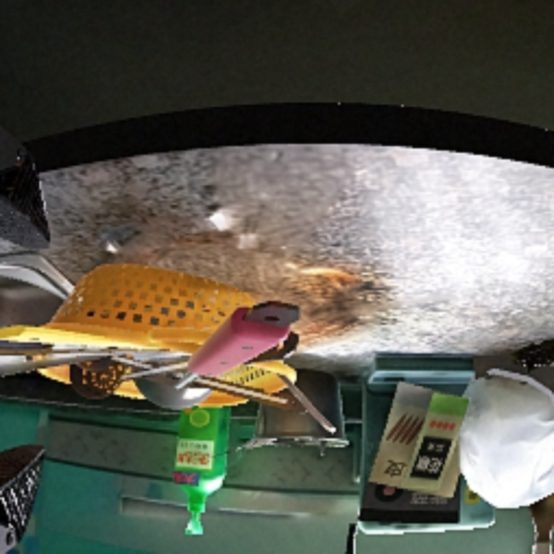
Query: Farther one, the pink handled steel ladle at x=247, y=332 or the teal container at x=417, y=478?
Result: The teal container lies farther out.
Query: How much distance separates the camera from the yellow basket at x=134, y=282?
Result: The yellow basket at x=134, y=282 sits about 28.9 centimeters away.
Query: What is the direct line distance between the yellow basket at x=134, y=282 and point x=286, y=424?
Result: Roughly 35.4 centimeters.
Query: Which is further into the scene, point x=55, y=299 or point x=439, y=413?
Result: Point x=55, y=299 is further.
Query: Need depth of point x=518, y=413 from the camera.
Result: Approximately 44.5 centimeters.
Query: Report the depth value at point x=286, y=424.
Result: I'd say 54.7 centimeters.
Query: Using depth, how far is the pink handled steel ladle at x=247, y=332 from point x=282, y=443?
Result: That's roughly 58.4 centimeters.
